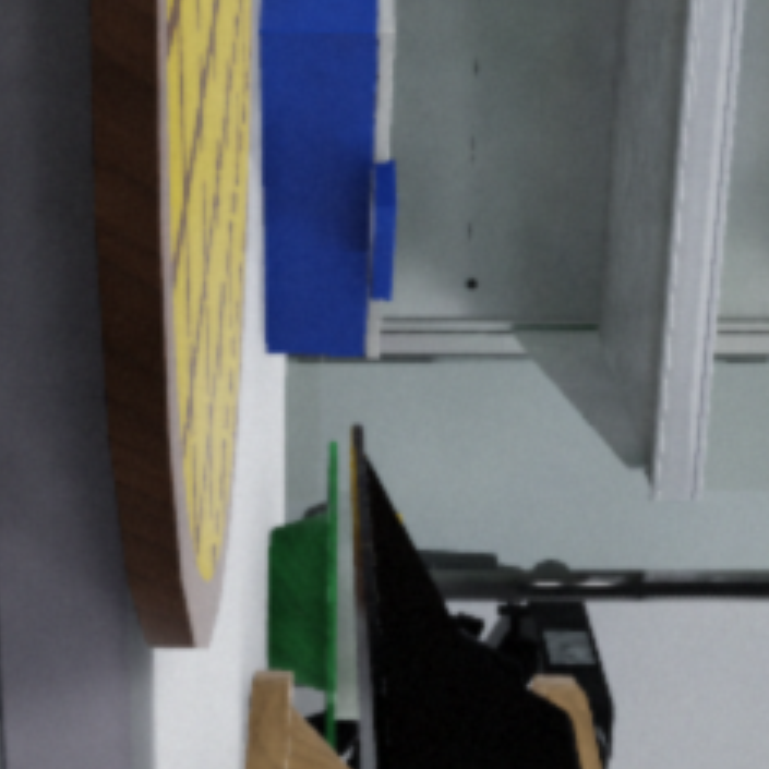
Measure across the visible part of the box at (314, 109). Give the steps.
True size ≈ 3.3 cm
Opposite edges: (262, 109), (388, 109)
Size in pixels = 388 - 262 = 126 px
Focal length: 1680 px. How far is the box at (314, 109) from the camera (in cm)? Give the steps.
Depth = focal length · true size / size in pixels = 1680 · 3.3 / 126 = 44.0 cm
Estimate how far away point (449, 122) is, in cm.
158.2
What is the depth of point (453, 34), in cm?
155.7
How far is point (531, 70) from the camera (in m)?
1.57
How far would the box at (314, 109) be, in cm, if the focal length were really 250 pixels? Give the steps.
Depth = focal length · true size / size in pixels = 250 · 3.3 / 126 = 6.5 cm
